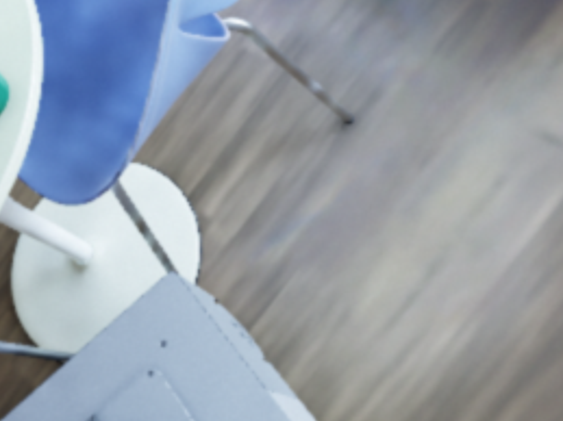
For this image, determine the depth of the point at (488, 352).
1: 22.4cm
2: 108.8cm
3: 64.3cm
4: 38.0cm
2
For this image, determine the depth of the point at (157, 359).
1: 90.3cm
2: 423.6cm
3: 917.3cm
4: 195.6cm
1
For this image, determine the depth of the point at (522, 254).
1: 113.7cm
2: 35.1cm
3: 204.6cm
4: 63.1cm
1
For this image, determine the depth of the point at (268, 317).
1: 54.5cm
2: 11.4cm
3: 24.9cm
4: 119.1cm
4
